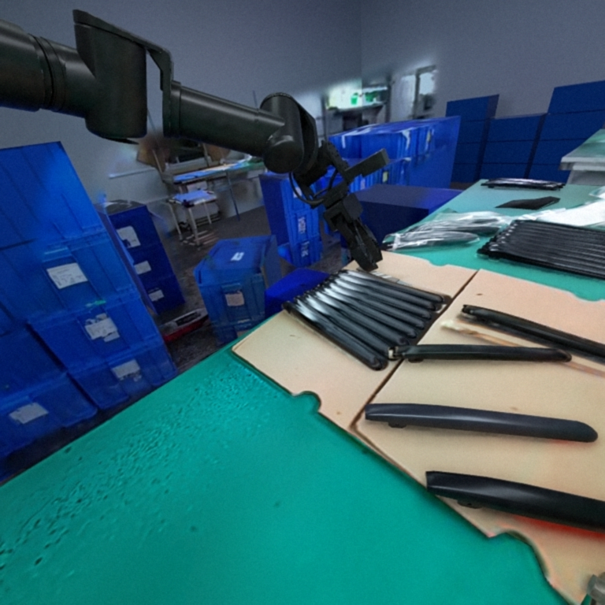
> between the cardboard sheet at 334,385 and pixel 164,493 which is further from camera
cardboard sheet at 334,385
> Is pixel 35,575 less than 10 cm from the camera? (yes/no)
No.
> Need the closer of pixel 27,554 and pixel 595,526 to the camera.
pixel 595,526
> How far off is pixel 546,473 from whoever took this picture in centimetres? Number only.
28.1
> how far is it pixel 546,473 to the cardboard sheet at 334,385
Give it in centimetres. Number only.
23.7
